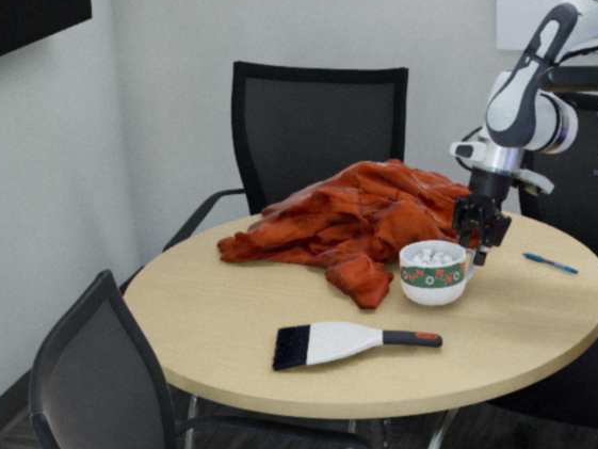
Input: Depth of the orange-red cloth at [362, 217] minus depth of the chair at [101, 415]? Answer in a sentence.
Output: I'd say 0.61 m.
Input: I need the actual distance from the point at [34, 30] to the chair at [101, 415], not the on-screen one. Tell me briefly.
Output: Straight line: 1.51 m.
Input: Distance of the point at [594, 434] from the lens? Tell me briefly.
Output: About 3.20 m.
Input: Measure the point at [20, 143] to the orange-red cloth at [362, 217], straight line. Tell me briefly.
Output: Somewhere around 1.27 m.
